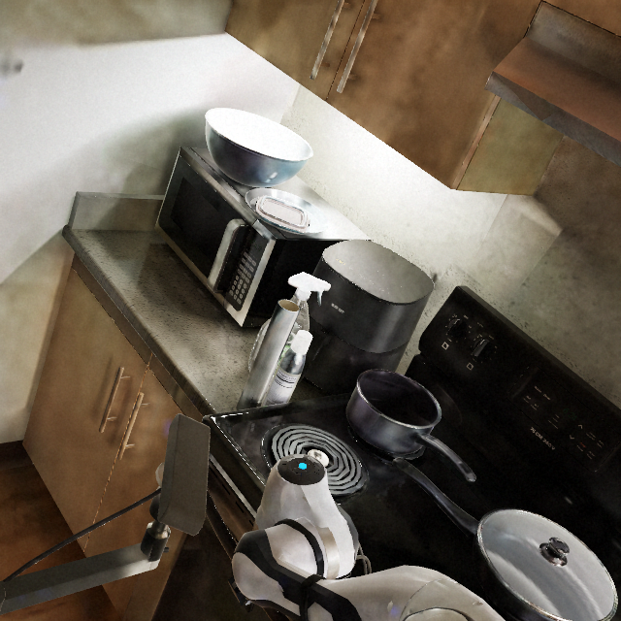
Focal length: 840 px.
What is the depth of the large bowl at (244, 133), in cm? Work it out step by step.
Physical size ≈ 24.9 cm
Edges: (205, 126), (297, 172)
Size in the image = √((297 - 205)² + (172 - 126)²) = 103 px
Distance from the camera = focal length · physical size / size in the image = 840 · 24.9 / 103 = 203.1 cm
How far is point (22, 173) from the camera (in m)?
2.022
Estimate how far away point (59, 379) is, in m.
2.325
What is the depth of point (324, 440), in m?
1.695
